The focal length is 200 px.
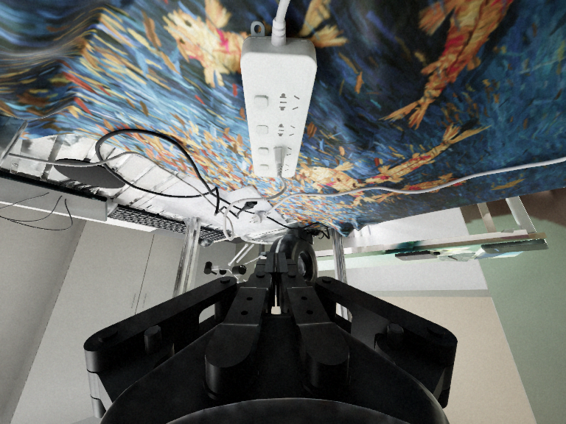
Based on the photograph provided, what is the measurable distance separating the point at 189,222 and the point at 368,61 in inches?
23.52

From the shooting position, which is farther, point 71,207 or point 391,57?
point 71,207

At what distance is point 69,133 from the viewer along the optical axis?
0.302 m

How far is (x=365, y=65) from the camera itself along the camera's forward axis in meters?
0.218

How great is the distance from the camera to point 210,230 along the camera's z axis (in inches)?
29.72

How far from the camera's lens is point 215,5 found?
0.558 ft

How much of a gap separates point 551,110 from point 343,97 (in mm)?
285

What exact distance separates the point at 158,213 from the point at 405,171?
2.227ft

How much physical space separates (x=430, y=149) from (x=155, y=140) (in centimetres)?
45.3

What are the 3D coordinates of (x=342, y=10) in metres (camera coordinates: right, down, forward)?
(0.051, -0.174, 0.176)

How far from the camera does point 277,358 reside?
6.2 centimetres

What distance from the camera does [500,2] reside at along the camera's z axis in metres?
0.172

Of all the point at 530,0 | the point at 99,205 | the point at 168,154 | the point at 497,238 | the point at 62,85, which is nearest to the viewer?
the point at 530,0

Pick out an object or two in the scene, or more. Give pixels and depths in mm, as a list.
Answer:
- keyboard (120,209): 572 mm
- white power strip (276,99): 223 mm
- black power cable (217,196): 442 mm

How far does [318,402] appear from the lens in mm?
26

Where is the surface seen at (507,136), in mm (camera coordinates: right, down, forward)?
(350, -118, 318)

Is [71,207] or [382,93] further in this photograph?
[71,207]

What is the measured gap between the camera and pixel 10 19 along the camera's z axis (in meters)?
0.127
